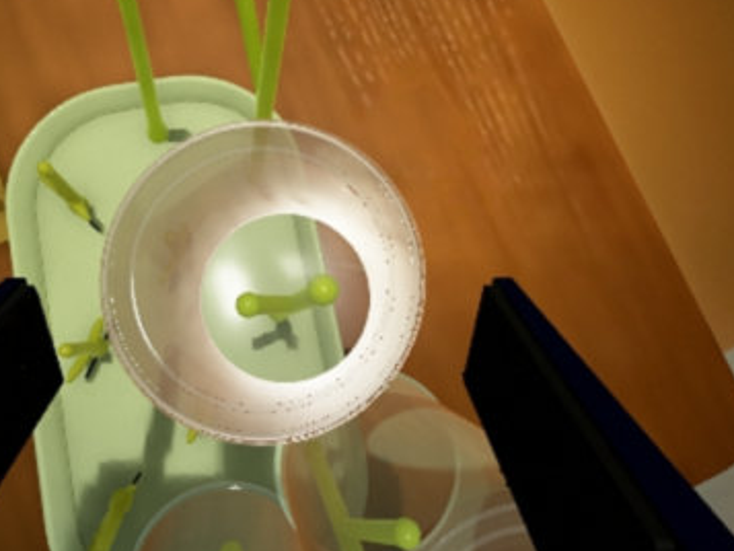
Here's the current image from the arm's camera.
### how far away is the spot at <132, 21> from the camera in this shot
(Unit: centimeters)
16.1

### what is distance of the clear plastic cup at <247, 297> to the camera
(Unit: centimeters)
9.8

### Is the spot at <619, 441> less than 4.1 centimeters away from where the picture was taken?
no

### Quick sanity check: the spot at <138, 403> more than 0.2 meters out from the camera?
yes

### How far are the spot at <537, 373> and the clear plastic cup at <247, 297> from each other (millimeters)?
56

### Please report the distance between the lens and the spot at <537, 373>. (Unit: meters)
0.075

